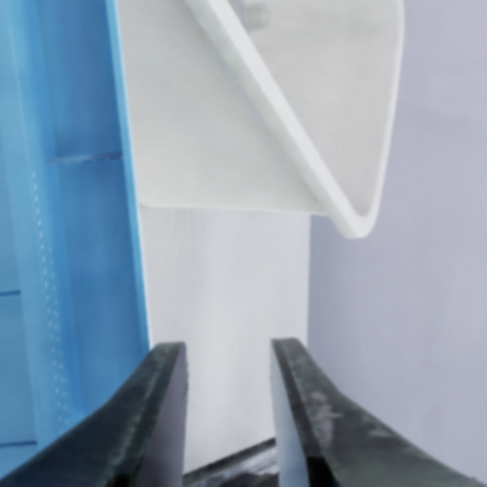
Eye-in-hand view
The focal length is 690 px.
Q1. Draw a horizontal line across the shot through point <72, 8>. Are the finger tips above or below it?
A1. Below.

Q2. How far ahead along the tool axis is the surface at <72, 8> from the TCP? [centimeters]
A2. 7.4 centimeters.

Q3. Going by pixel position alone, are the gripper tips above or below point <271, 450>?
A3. Above.

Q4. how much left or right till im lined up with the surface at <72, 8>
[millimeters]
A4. 34 millimeters left.

